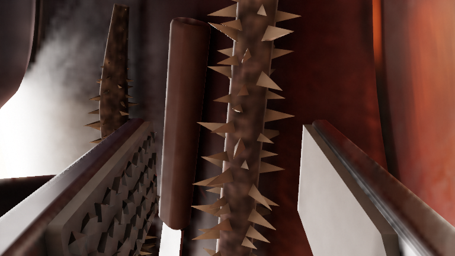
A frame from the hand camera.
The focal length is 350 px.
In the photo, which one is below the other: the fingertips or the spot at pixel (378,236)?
the spot at pixel (378,236)

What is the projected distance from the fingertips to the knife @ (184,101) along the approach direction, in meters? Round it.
0.05 m

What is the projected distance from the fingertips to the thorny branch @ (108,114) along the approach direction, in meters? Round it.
0.09 m

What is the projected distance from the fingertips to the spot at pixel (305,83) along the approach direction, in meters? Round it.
0.02 m

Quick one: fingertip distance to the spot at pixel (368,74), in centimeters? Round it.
4 cm

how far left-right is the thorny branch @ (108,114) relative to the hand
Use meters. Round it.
0.06 m to the left

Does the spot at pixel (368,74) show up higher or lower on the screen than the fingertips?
higher

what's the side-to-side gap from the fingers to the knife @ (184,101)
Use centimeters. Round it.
2 cm to the left

